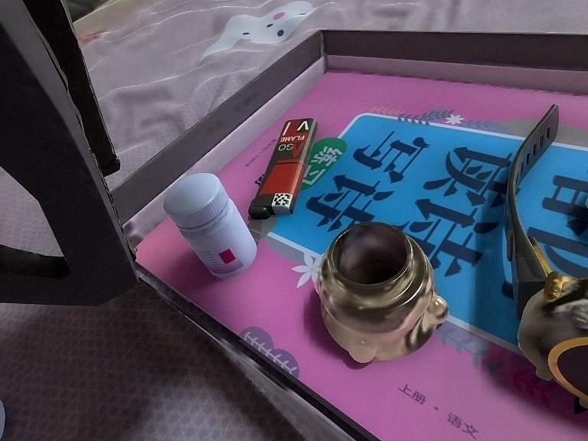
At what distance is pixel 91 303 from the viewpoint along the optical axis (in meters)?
0.080

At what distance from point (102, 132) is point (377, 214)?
0.120 metres

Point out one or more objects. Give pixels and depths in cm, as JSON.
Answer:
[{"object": "gold black wristwatch", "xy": [542, 340], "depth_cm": 9.8}, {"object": "red black lighter", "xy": [270, 193], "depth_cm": 18.9}, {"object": "white pill bottle", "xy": [219, 246], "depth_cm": 15.2}, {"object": "gold round container", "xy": [384, 265], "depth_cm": 13.9}]

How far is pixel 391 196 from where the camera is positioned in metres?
0.176

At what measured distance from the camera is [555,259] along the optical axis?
0.135 m

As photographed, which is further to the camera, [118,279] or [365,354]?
[365,354]

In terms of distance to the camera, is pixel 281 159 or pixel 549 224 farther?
pixel 281 159

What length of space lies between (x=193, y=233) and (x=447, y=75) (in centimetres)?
19.9

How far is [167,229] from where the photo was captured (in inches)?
8.10

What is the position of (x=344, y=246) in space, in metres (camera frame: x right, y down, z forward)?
(0.018, 0.009, 0.128)

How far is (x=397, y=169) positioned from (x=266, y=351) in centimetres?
11.5

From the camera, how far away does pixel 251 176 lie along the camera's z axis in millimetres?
218

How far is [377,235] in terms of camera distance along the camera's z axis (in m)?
0.127

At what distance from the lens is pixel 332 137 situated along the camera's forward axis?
8.84 inches

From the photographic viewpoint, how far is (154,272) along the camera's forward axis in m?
0.186

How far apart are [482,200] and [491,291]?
4.8 cm

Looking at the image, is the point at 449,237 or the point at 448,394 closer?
the point at 448,394

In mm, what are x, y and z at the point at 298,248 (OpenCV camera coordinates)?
(2, 13, 168)
